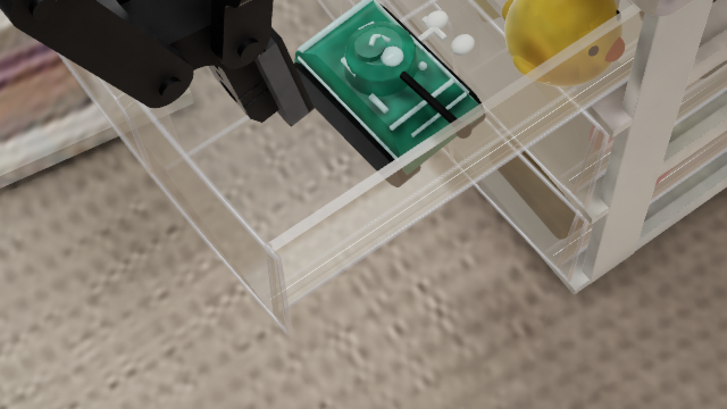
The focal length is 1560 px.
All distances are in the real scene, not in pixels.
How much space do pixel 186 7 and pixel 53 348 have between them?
0.906 feet

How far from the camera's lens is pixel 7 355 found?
1.857ft

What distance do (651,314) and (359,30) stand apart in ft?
0.62

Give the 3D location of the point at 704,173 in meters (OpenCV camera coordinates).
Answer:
(0.128, -0.012, 0.585)

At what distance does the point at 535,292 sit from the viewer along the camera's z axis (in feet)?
1.88

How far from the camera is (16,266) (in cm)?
58.1

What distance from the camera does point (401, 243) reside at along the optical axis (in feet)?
1.91

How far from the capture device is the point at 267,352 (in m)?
0.56

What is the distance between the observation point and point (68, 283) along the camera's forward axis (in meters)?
0.58

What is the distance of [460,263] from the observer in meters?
0.58

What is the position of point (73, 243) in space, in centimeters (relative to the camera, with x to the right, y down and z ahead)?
(-10.9, 1.5, 58.5)

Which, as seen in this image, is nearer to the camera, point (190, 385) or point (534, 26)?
point (534, 26)

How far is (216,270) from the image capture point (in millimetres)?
579

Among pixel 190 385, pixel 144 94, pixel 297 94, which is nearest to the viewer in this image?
pixel 144 94

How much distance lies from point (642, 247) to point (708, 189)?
1.26 inches

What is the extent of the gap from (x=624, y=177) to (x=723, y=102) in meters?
0.06

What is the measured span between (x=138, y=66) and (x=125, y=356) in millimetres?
279

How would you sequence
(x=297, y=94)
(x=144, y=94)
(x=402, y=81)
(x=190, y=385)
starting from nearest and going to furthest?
1. (x=144, y=94)
2. (x=297, y=94)
3. (x=402, y=81)
4. (x=190, y=385)

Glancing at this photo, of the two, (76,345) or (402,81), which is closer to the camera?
(402,81)

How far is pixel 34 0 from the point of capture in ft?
0.88

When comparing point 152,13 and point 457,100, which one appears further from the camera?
point 457,100

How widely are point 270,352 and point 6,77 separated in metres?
0.15

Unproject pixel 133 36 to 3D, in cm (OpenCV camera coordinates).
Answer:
(-4.3, -3.1, 29.4)
